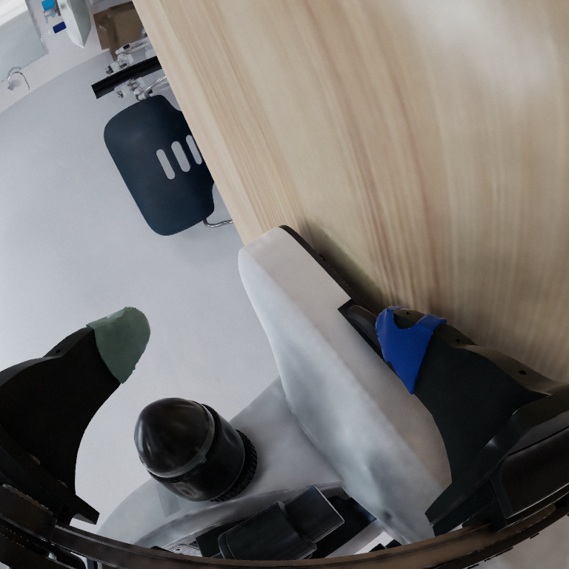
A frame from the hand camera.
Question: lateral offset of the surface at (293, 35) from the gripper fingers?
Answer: Right by 1.5cm

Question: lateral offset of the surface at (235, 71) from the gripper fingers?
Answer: Left by 1.3cm

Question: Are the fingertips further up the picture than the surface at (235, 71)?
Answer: No

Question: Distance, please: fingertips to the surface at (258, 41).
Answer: ~12.3cm

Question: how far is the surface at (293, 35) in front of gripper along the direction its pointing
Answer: ~2.2cm

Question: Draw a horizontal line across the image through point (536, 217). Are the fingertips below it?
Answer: Yes

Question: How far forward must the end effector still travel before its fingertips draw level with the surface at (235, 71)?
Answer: ~7.3cm

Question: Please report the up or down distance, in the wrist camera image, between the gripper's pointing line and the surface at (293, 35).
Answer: Up by 11.1cm

